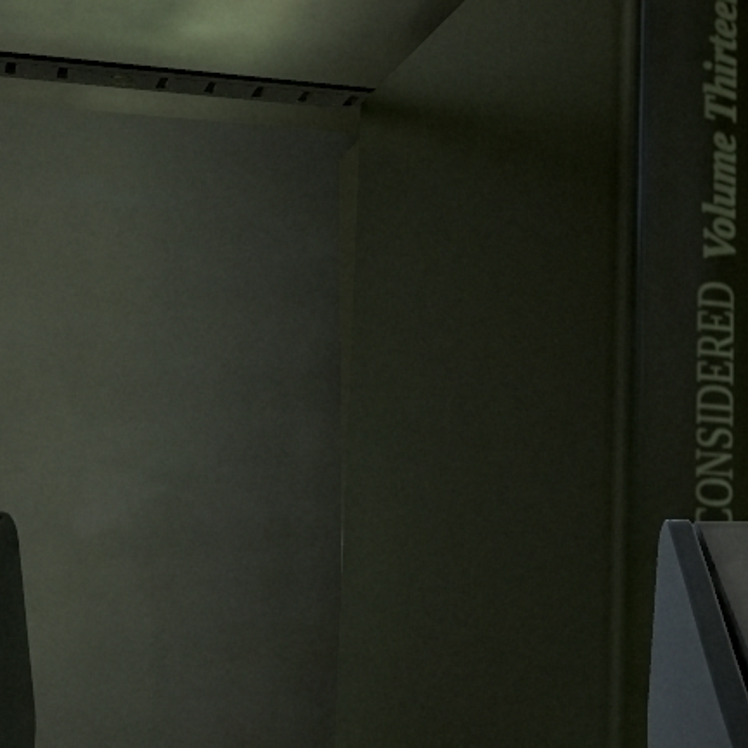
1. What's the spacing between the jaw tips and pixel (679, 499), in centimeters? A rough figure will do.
10 centimeters.
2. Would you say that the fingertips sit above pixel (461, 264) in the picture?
No.
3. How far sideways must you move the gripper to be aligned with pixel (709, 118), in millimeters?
Right by 48 millimeters.
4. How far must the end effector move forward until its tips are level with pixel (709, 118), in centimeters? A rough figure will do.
11 centimeters.
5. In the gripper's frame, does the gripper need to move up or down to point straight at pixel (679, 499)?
Down.
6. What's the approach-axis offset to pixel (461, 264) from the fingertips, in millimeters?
169 millimeters.
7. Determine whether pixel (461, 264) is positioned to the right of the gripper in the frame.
Yes.
